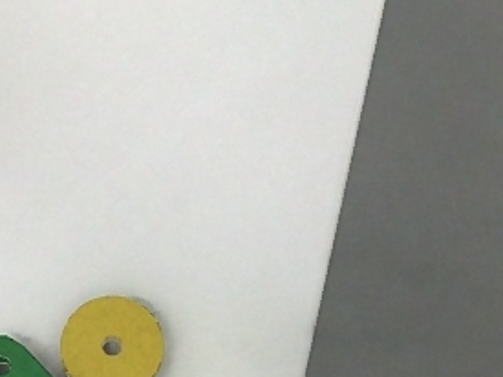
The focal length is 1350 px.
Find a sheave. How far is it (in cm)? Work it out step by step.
Pixel: (97, 330)
Opposite edges: (60, 347), (164, 347)
Span in pixels = 164 - 60 = 104 px
Real span ≈ 5.6 cm
Depth = focal length × real span / span in pixels = 1350 × 5.6 / 104 = 72.7 cm
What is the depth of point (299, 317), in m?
0.758
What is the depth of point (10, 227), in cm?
75.6
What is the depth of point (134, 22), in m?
0.791
